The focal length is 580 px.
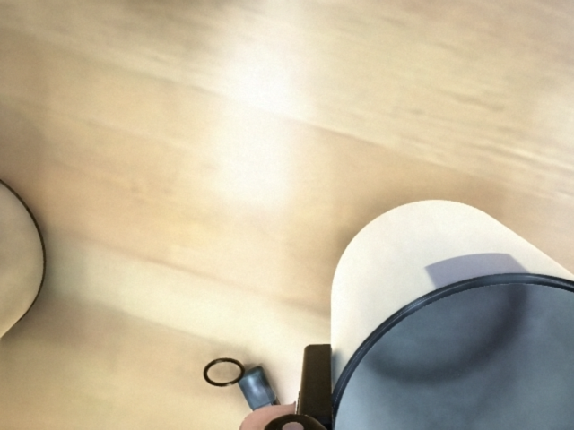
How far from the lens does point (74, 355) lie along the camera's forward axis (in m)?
0.265

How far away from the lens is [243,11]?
0.755ft

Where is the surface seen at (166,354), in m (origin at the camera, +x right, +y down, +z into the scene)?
(-0.054, 0.063, 0.262)

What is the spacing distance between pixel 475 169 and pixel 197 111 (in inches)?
4.57

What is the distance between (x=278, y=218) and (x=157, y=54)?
0.083m

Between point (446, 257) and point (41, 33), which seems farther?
point (41, 33)

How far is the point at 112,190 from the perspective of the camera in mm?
248

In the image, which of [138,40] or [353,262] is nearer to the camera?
[353,262]

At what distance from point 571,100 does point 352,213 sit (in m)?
0.097

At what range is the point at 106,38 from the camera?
0.235 meters

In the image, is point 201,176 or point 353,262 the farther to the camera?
point 201,176

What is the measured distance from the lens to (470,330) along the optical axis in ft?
0.700

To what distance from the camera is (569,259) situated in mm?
243

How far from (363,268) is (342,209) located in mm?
80

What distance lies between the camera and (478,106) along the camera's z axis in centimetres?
23.3

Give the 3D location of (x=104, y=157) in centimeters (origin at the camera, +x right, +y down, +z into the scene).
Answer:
(-7.7, -2.4, 24.5)

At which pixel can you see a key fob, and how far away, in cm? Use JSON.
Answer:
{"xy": [259, 395], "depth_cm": 25.5}

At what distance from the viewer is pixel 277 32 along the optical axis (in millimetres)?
231
